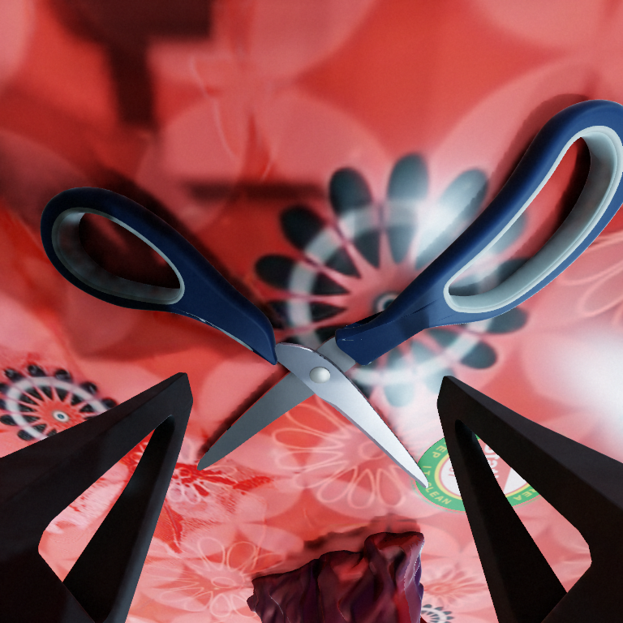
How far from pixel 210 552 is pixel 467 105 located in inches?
11.09

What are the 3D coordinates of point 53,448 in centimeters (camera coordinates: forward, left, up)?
(6.3, 5.1, -2.7)

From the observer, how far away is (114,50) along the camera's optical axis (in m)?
0.088

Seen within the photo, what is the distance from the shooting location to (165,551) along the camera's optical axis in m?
0.219

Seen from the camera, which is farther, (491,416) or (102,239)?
(102,239)

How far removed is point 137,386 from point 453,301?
5.49 inches

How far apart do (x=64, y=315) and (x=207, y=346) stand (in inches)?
2.28

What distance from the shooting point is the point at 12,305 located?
0.128m

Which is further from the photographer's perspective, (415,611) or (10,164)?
(415,611)

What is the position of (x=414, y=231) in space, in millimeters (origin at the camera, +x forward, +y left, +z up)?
(109, -35, 27)

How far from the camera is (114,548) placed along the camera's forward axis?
82 millimetres

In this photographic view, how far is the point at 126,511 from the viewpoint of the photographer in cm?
8.7

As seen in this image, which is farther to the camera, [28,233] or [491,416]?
[28,233]

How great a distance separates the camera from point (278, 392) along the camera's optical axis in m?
0.138

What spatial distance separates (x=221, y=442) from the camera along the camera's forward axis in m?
0.155

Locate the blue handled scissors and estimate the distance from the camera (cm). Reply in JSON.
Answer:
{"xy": [350, 345], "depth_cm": 12.0}

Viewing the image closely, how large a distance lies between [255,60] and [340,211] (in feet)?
0.156

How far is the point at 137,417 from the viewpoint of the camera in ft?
0.269
